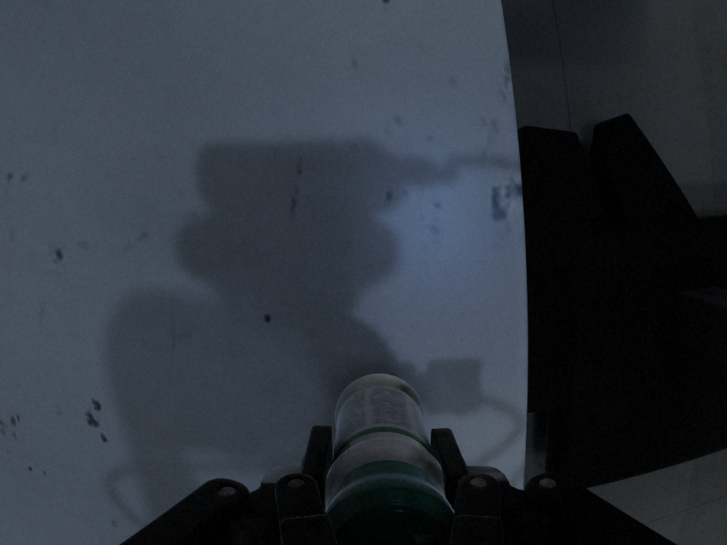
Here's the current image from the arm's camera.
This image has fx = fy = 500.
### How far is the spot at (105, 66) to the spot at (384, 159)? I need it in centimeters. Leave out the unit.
15.2

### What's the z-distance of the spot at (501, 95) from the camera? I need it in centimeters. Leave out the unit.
21.8

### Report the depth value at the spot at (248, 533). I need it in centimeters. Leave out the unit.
12.1

